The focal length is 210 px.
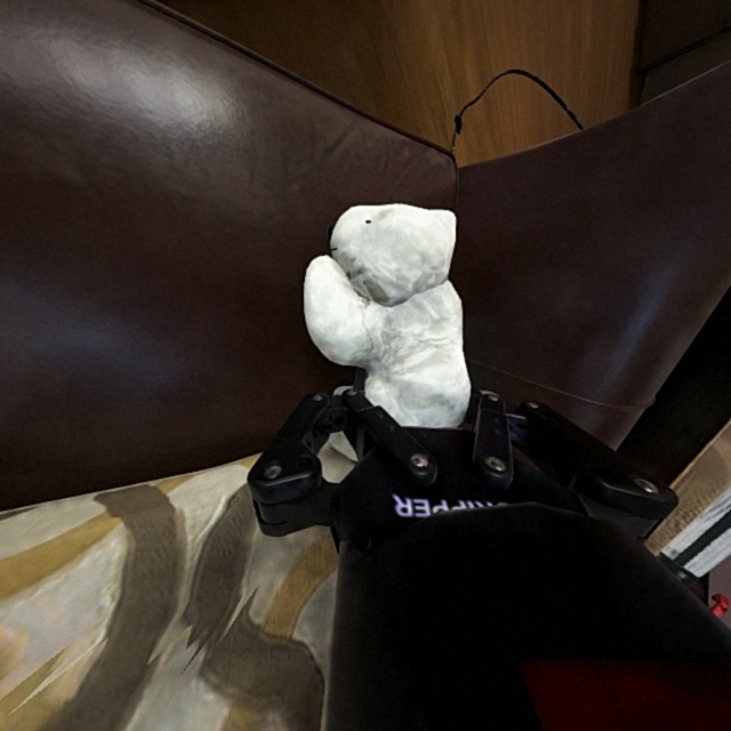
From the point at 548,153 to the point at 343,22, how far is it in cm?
66.4

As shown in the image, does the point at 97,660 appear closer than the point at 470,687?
No

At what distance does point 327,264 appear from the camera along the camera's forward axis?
129 mm

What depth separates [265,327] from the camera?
0.547 ft

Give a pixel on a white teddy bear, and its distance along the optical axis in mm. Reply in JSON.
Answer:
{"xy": [382, 287], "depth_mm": 124}

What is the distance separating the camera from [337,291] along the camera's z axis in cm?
12.6

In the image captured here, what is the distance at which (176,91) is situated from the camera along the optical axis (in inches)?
4.71

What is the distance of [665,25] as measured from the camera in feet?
2.667

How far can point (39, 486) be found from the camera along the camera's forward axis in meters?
0.143

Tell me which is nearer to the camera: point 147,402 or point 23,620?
point 23,620

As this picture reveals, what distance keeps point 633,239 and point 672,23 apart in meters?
1.641

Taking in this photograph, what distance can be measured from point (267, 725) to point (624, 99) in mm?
2051

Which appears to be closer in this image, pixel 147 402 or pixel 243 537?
pixel 243 537

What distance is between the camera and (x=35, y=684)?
8.3cm

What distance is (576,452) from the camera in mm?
90

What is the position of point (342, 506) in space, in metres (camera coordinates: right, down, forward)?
(-0.007, 0.043, 0.065)

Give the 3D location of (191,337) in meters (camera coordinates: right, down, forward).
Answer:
(-0.120, -0.019, 0.147)

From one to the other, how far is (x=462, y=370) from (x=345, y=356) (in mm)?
71
